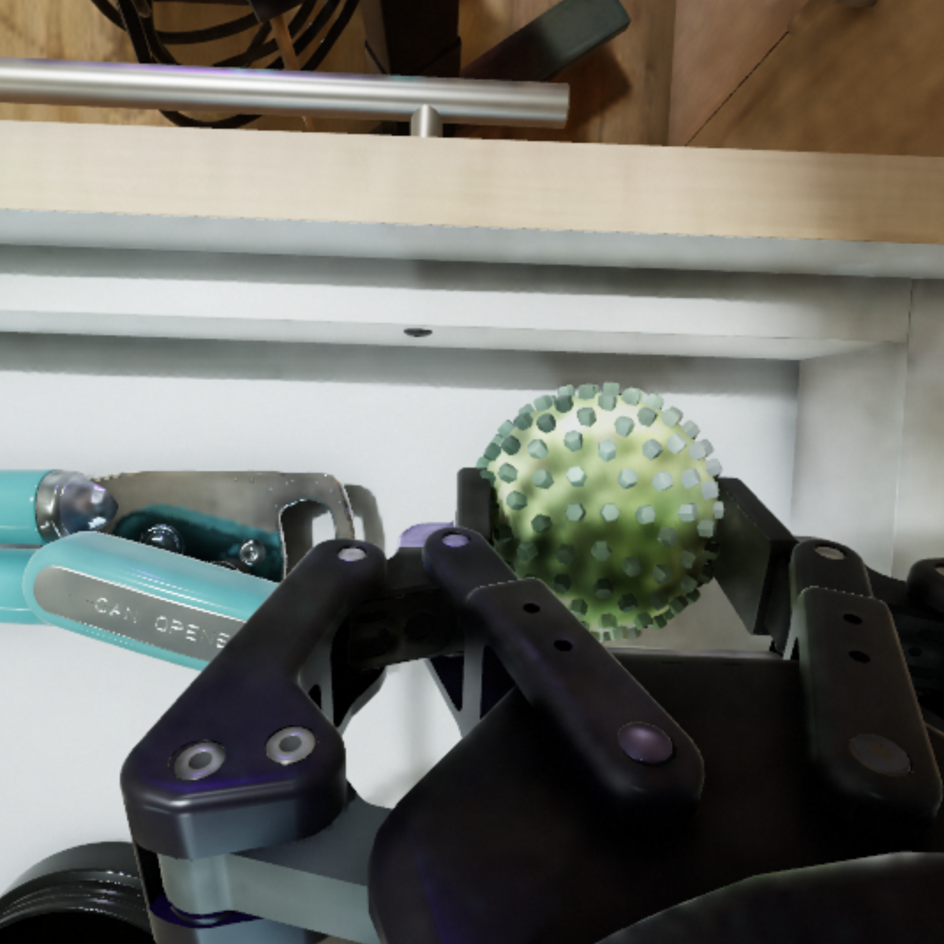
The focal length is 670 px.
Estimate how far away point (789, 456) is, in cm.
22.3
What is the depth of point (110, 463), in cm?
22.1
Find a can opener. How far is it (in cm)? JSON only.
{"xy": [136, 576], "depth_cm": 17.4}
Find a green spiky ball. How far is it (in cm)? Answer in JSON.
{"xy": [621, 528], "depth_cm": 14.8}
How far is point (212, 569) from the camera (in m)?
0.187
